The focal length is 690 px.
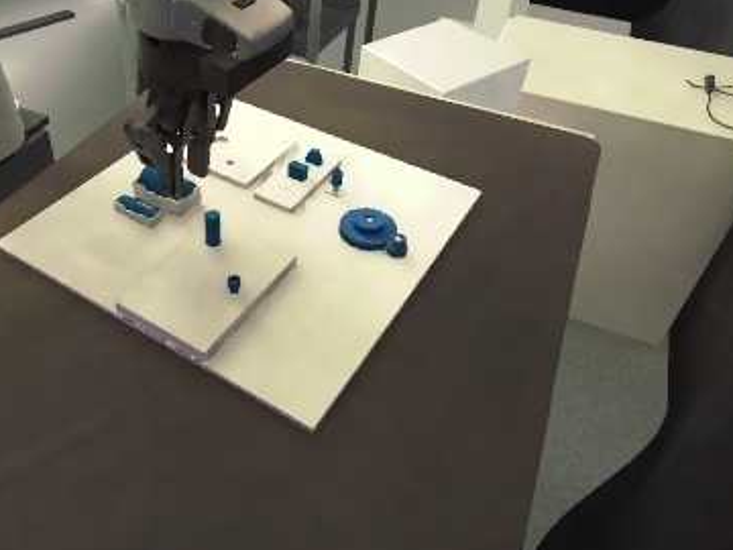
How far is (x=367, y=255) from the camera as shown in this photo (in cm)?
71.5

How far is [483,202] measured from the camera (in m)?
0.815

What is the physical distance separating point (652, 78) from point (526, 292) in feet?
3.576

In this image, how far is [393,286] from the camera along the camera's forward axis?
68.8cm

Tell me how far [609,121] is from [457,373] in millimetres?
1031

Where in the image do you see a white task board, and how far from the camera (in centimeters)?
(170, 276), 63.9 centimeters

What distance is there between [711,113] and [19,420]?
4.754ft

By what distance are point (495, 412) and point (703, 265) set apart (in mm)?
1213

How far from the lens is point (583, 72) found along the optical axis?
157.8 centimetres

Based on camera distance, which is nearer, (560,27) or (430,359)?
(430,359)

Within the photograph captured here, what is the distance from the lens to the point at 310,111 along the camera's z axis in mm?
921

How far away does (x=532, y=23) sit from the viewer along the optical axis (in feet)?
5.747

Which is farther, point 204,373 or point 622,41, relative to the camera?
point 622,41

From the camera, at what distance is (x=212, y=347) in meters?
0.590

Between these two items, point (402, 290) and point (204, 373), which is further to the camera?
point (402, 290)

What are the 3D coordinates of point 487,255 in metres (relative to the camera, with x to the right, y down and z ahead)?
(0.125, -0.022, 0.748)

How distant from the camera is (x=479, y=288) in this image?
2.332 feet

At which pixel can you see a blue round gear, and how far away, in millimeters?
[349, 223], 734 millimeters

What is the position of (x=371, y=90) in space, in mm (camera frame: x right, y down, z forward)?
(7, -265, 979)
